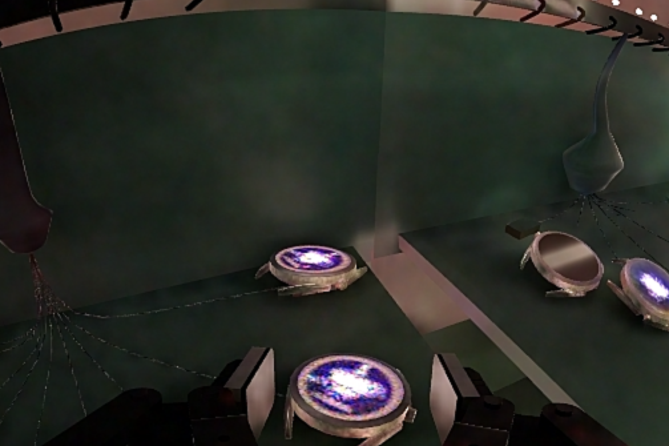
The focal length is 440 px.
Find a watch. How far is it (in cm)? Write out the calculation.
Position in the image: (359, 405)
Opposite edges: (290, 383), (402, 425)
Size in pixels = √((402 - 290)² + (425 - 383)²) = 120 px
True size ≈ 4.4 cm
Depth = focal length × true size / size in pixels = 440 × 4.4 / 120 = 16.1 cm
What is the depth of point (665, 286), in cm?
21.3
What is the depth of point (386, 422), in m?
0.144
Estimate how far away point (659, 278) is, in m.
0.216
